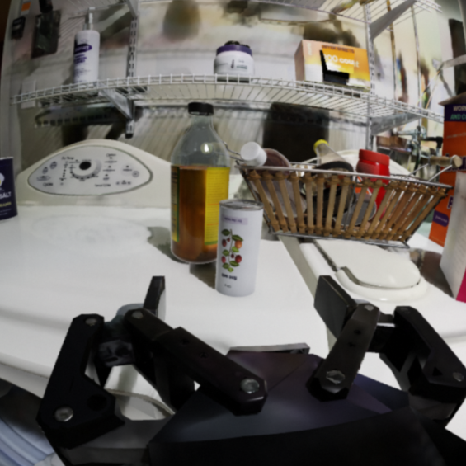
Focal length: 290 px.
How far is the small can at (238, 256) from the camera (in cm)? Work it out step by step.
Actual size ≈ 9.5 cm
Opposite edges: (237, 296), (241, 198)
Size in the image = √((241 − 237)² + (296 − 198)²) = 98 px
Depth = focal length × actual size / size in the image = 290 × 9.5 / 98 = 28.1 cm
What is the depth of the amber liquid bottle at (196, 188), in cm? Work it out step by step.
Actual size ≈ 6.7 cm
Opposite edges: (170, 188), (229, 188)
Size in the image = 229 − 170 = 59 px
Depth = focal length × actual size / size in the image = 290 × 6.7 / 59 = 32.9 cm
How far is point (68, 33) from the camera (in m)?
0.796
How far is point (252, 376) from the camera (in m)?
0.072
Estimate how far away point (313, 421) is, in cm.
6.2
